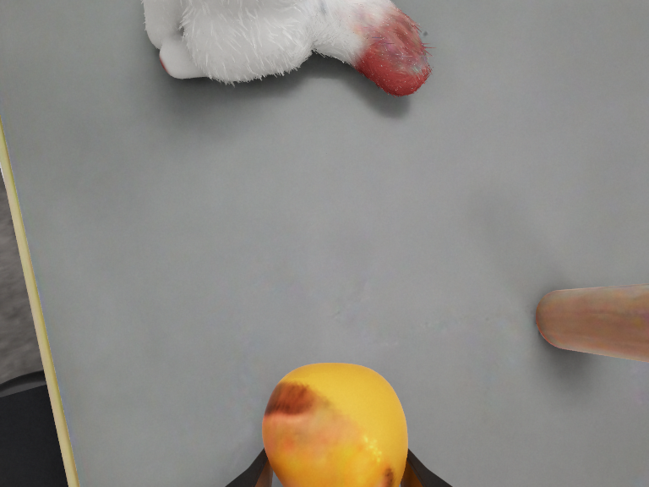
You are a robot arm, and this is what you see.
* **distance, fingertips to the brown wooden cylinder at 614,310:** 173 mm.
